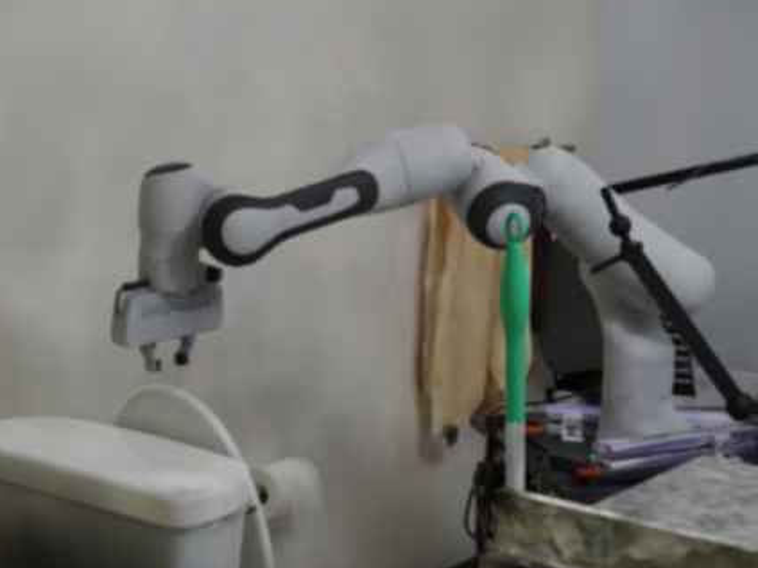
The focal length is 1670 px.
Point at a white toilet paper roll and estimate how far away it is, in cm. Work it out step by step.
Pixel: (296, 493)
Edges: (279, 460), (298, 515)
Apparent span = √((298 − 279)² + (515 − 460)²) = 58 px
Actual span ≈ 11.8 cm
Depth = focal length × actual span / apparent span = 1670 × 11.8 / 58 = 339.8 cm
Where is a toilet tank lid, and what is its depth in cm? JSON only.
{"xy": [9, 452], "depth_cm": 237.1}
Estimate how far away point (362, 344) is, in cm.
361.7
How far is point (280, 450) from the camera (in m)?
3.446
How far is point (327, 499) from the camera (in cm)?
360.2
